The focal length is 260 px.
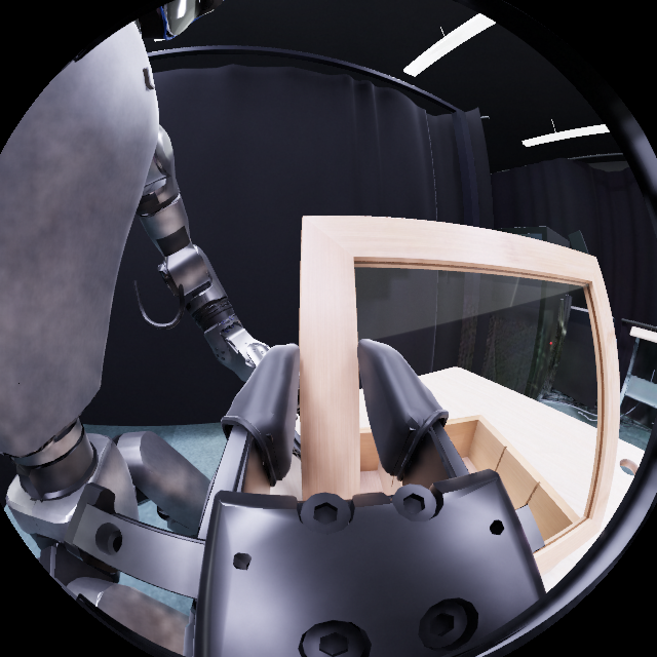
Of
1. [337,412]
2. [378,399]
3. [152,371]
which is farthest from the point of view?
[152,371]

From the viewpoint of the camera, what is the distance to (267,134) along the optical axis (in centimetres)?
101.9

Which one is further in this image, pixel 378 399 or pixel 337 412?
pixel 337 412

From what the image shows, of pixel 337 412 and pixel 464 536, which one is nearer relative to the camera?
pixel 464 536

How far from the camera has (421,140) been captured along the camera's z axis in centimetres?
133.3

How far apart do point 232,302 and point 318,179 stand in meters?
0.75

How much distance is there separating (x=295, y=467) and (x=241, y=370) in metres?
0.16

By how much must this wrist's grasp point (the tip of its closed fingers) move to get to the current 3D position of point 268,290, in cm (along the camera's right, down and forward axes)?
(-28.6, -19.0, 108.6)

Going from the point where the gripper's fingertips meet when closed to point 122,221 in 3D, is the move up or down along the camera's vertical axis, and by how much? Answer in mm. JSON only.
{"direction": "up", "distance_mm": 88}

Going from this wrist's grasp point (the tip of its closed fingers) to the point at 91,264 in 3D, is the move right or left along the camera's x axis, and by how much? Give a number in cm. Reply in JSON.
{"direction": "left", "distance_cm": 15.2}

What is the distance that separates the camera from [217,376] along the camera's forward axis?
1.18m

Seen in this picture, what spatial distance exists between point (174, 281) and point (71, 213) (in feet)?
0.82

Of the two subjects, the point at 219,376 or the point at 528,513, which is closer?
the point at 528,513

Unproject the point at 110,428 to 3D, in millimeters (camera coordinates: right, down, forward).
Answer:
(-1438, 660, 1165)

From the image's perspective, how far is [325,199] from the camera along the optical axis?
1.19m

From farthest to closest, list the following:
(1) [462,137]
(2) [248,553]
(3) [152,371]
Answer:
(1) [462,137]
(3) [152,371]
(2) [248,553]

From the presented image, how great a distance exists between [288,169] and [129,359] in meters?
1.24

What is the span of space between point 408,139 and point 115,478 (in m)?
1.85

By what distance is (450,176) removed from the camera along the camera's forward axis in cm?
146.2

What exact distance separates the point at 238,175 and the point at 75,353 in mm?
1222

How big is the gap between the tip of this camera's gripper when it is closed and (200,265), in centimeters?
30.4

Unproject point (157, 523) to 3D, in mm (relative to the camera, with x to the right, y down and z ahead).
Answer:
(-675, 768, 642)

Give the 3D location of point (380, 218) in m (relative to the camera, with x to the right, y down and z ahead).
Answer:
(0.025, -0.054, 0.116)

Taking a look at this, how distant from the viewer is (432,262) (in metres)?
0.11

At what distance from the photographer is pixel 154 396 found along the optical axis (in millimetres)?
1087

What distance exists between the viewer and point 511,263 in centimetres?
11.3

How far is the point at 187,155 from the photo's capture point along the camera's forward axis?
0.92 metres
